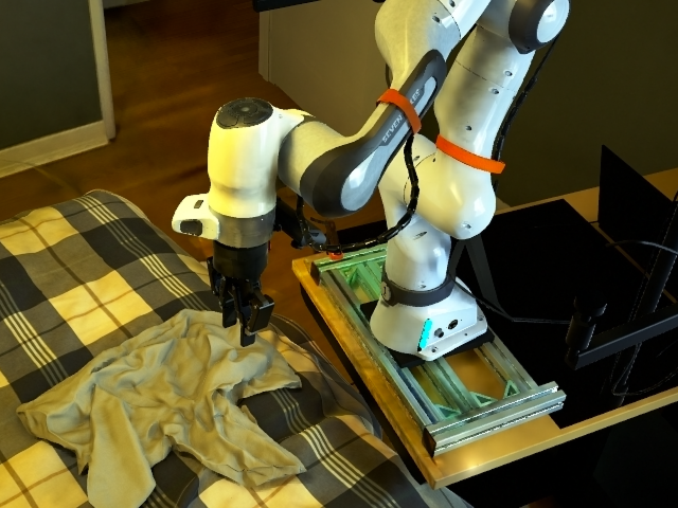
distance the spot at x=473, y=425 to the crumpled cloth at x=182, y=359 ... 0.58m
camera depth of the crumpled cloth at x=182, y=359 ... 1.73m
depth at the spot at x=346, y=394 ... 1.85m
greater camera distance (the spot at x=171, y=481, the spot at x=429, y=31) ... the spot at x=171, y=481
more distant: the spot at x=163, y=305 or the spot at x=473, y=425 ... the spot at x=163, y=305
the spot at x=594, y=414 depth estimate ... 1.60m
